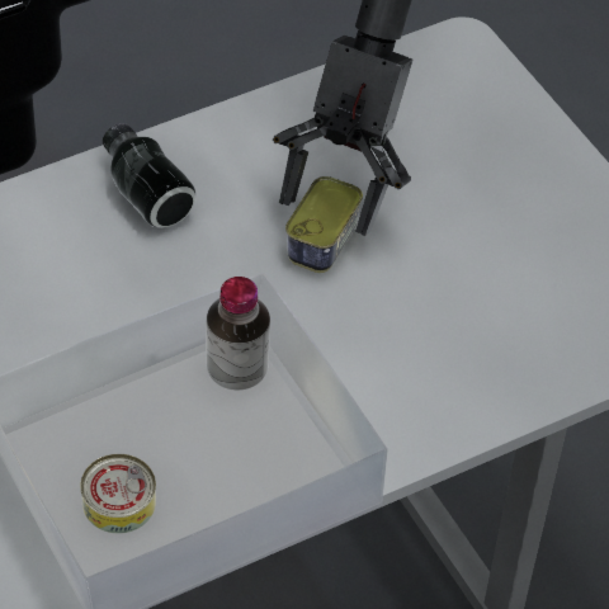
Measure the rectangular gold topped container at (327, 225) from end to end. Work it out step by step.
Real size ≈ 11.0 cm
Edges: (297, 265), (347, 182)
Apparent size = √((347 - 297)² + (265 - 182)²) = 97 px
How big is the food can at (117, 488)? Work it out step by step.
Real size ≈ 8.2 cm
Edges: (117, 454), (117, 532)
Apparent size = 532 - 454 = 78 px
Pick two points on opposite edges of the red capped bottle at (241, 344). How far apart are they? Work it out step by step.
Real size ≈ 6.5 cm
Edges: (205, 344), (268, 344)
Apparent size = 268 - 205 = 63 px
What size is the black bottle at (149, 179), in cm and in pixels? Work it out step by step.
Real size ≈ 12.4 cm
Edges: (114, 138), (182, 219)
Apparent size = √((182 - 114)² + (219 - 138)²) = 106 px
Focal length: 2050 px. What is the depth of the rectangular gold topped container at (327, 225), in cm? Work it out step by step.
Distance from the camera = focal length · real size / apparent size = 2050 · 11.0 / 97 = 232.5 cm
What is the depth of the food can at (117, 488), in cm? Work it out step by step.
Distance from the camera = focal length · real size / apparent size = 2050 · 8.2 / 78 = 215.5 cm
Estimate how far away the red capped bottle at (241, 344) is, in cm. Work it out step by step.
Distance from the camera = focal length · real size / apparent size = 2050 · 6.5 / 63 = 211.5 cm
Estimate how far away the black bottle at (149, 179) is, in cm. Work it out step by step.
Distance from the camera = focal length · real size / apparent size = 2050 · 12.4 / 106 = 239.8 cm
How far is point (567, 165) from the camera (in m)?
2.356
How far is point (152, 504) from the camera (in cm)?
205.1
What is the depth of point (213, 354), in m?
2.122
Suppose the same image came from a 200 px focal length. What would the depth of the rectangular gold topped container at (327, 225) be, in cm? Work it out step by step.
Distance from the camera = focal length · real size / apparent size = 200 · 11.0 / 97 = 22.7 cm
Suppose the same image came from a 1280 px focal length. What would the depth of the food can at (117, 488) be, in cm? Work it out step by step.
Distance from the camera = focal length · real size / apparent size = 1280 · 8.2 / 78 = 134.6 cm
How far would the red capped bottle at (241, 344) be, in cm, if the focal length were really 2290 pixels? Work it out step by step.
Distance from the camera = focal length · real size / apparent size = 2290 · 6.5 / 63 = 236.3 cm
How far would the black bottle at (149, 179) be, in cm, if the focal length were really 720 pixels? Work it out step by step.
Distance from the camera = focal length · real size / apparent size = 720 · 12.4 / 106 = 84.2 cm
